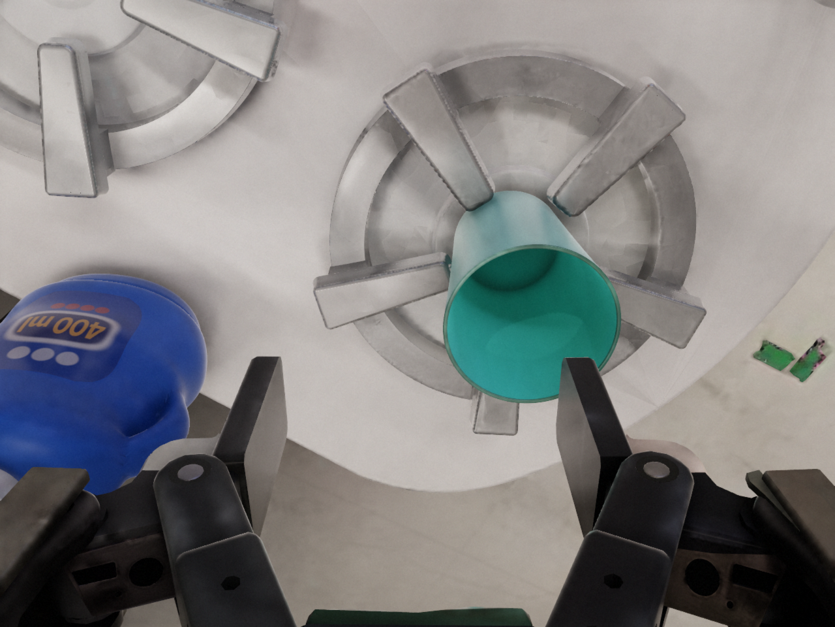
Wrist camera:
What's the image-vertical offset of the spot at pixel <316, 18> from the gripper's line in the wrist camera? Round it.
3 inches up.
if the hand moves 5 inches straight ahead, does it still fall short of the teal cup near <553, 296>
No.
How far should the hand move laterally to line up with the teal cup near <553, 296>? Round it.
2 inches right.
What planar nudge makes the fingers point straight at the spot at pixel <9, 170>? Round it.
6 inches left, 1 inch up.
